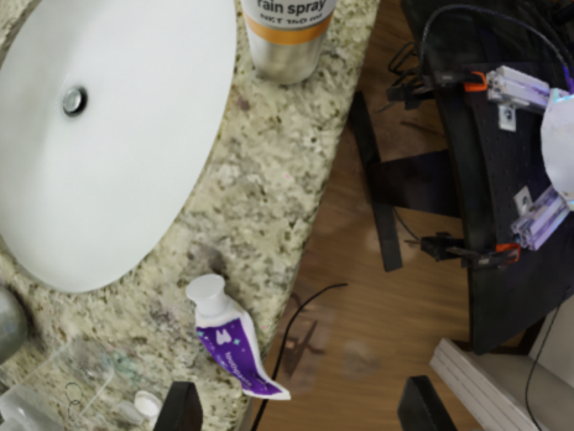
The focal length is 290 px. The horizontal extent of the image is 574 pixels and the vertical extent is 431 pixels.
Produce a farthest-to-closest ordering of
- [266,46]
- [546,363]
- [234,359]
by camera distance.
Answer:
1. [546,363]
2. [234,359]
3. [266,46]

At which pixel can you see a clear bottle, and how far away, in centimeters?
(43, 413), 12.9 centimeters

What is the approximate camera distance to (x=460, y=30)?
32.9cm

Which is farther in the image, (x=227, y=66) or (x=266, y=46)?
(x=227, y=66)

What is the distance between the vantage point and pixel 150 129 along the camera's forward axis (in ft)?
1.125

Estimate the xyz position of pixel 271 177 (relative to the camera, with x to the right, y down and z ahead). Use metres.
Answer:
(-0.012, -0.030, 0.229)

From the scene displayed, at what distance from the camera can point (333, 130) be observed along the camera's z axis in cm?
22.7

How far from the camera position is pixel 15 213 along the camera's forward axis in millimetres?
286

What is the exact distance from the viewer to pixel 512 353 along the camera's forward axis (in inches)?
43.12

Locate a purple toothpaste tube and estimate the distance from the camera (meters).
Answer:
(236, 347), 0.223 meters

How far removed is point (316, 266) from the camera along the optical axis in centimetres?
109.1

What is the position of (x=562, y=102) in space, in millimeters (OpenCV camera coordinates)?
(380, -148, 254)

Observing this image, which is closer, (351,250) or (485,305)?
(485,305)

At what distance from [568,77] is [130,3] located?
661mm

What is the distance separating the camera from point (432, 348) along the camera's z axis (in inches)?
45.42

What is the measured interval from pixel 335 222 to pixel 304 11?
986 millimetres

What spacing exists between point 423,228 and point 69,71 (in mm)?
1208

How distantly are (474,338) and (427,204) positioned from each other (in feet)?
1.070

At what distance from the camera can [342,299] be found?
1.108 m
